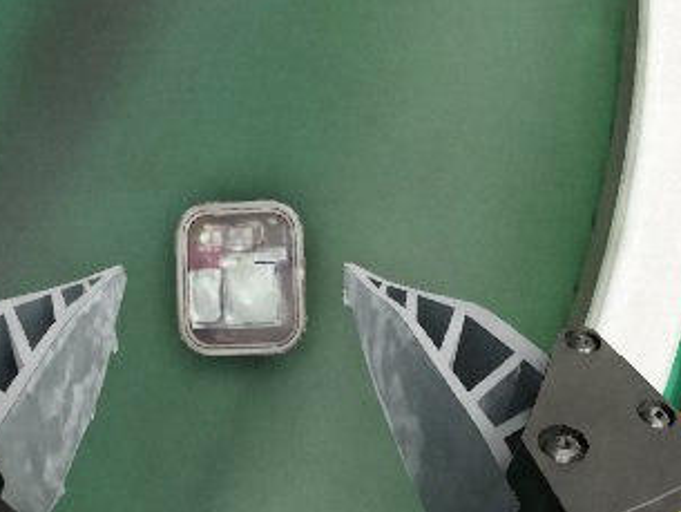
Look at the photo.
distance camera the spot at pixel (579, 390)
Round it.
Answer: 2 inches
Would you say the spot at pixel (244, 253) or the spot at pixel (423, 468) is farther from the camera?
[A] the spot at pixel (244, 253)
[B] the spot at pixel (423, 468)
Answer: [A] the spot at pixel (244, 253)
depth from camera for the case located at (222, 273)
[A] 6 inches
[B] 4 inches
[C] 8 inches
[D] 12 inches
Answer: [A] 6 inches
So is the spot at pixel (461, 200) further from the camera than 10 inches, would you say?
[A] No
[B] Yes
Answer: [A] No
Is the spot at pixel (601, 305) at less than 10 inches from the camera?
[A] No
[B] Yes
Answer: [B] Yes
